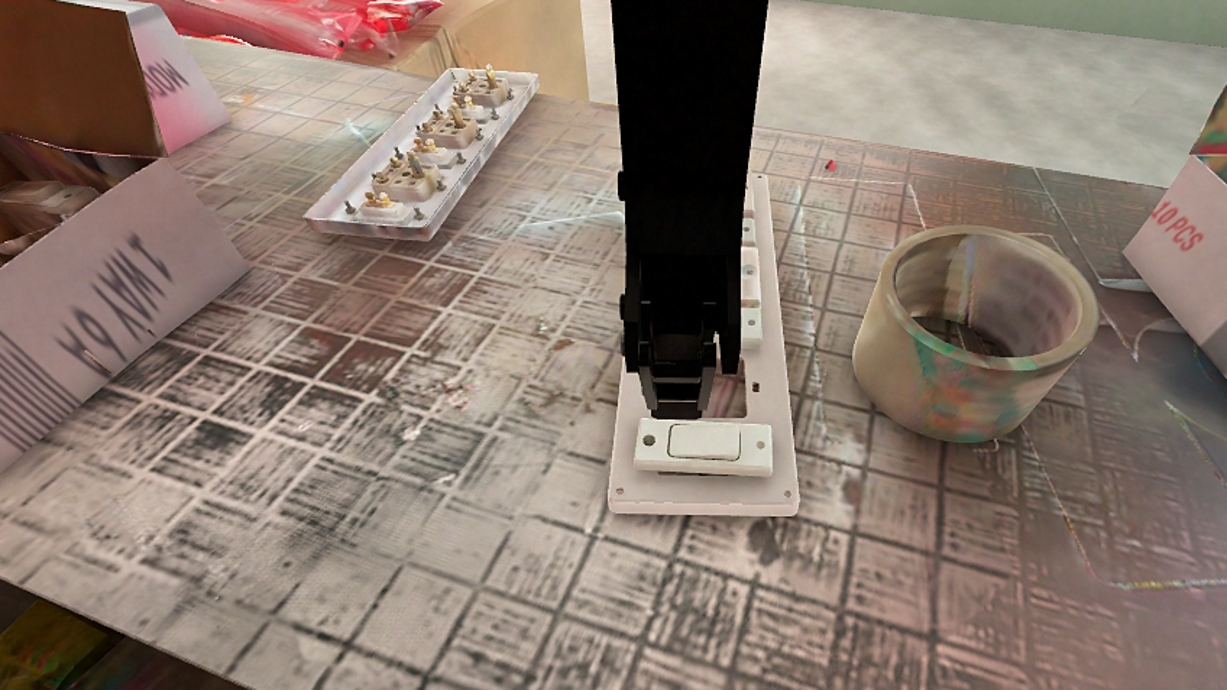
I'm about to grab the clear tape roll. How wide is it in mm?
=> 82 mm
